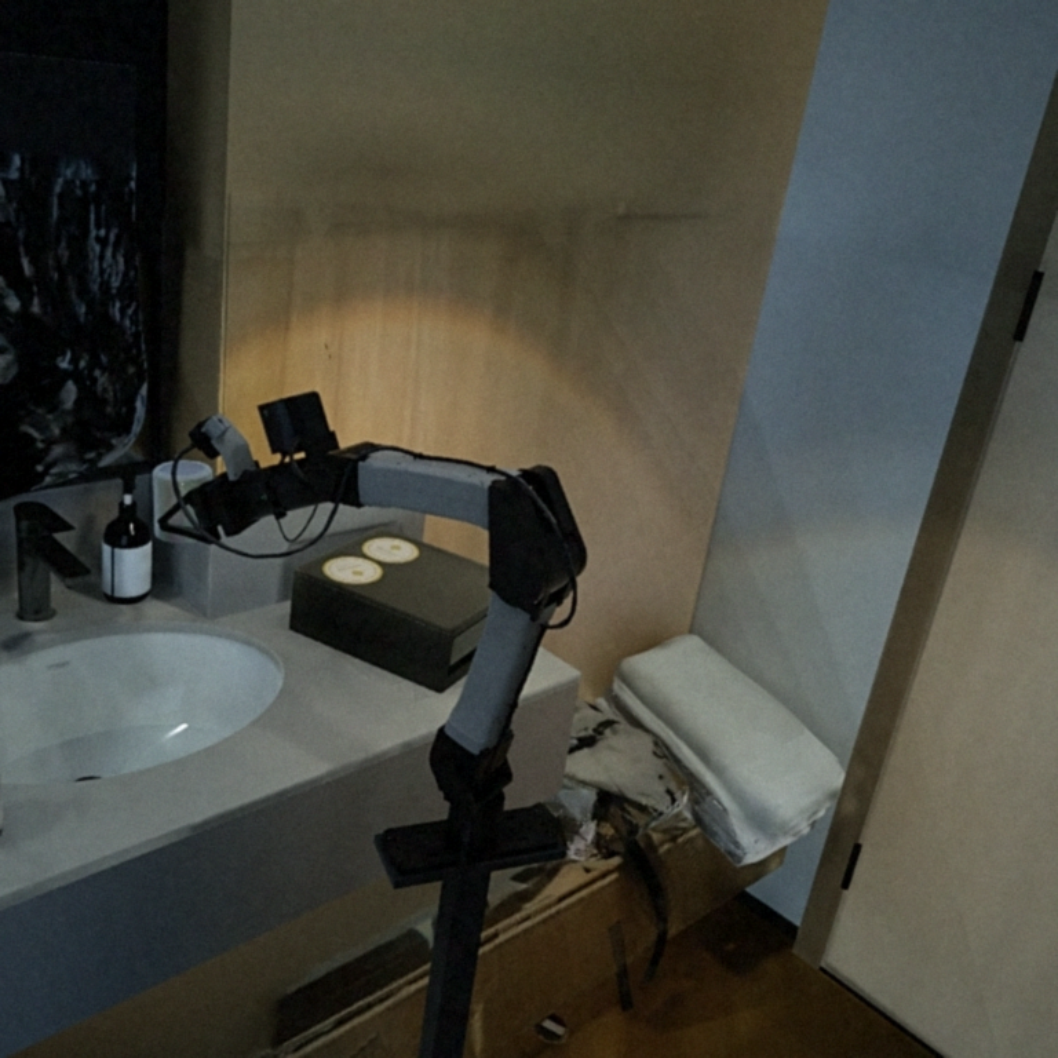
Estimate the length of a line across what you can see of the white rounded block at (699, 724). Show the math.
Real span ≈ 45.3 cm
Edges: (631, 656), (807, 832)
Span in the image = sqrt((807 - 631)^2 + (832 - 656)^2) = 249 px
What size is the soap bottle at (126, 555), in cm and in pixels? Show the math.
Real span ≈ 15.3 cm
Edges: (126, 494), (126, 604)
Span in the image = 604 - 494 = 110 px
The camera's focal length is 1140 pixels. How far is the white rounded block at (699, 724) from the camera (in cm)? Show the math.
Depth = focal length * real span / span in the image = 1140 * 45.3 / 249 = 207.4 cm
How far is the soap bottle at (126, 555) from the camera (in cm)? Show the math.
Depth = focal length * real span / span in the image = 1140 * 15.3 / 110 = 158.6 cm
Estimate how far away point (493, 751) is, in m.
1.249
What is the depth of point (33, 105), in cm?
124.4
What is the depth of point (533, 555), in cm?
110.2
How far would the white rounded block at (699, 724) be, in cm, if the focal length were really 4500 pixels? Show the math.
Depth = focal length * real span / span in the image = 4500 * 45.3 / 249 = 818.7 cm
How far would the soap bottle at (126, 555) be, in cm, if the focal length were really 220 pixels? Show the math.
Depth = focal length * real span / span in the image = 220 * 15.3 / 110 = 30.6 cm
